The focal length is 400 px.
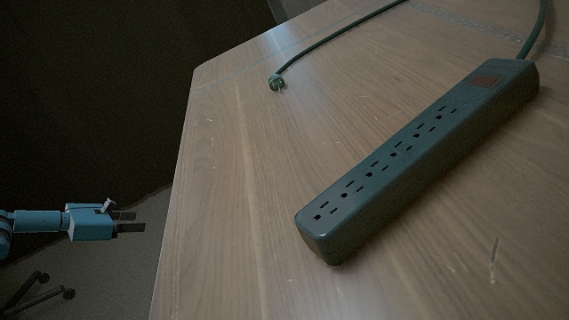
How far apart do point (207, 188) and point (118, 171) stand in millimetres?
2133

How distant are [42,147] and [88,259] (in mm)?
692

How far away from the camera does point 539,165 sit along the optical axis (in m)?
0.306

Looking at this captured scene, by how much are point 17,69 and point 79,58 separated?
0.308 meters

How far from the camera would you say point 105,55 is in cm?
212.9

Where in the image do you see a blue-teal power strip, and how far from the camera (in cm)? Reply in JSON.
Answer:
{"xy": [354, 199], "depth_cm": 31.2}

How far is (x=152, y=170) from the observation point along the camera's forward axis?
248.4 cm

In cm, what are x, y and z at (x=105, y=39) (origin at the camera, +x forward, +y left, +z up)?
(207.9, 93.1, 62.6)

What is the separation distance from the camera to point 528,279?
0.241 metres

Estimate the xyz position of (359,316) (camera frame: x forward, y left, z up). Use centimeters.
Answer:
(27.0, -5.1, -10.5)

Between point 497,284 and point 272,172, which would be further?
point 272,172

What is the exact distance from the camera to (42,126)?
2247 mm

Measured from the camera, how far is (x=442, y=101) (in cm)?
36.8

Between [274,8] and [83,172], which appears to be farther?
[83,172]

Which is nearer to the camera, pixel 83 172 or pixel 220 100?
pixel 220 100

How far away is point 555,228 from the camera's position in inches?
10.25

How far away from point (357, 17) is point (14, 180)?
7.785 ft

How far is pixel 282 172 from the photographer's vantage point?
456mm
